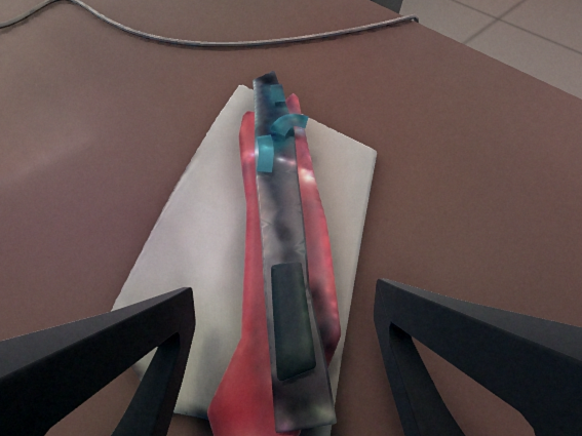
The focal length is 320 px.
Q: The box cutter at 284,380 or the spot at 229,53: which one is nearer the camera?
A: The box cutter at 284,380 is closer to the camera.
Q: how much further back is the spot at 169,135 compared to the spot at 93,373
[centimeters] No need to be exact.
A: by 12 cm
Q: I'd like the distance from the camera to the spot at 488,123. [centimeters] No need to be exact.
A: Somewhere near 18 cm.
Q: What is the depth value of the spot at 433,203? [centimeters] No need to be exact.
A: 15 cm, roughly.
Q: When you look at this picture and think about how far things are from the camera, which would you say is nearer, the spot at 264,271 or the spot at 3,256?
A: The spot at 264,271, by the look of it.
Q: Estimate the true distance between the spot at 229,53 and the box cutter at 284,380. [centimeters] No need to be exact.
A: Just about 20 cm.
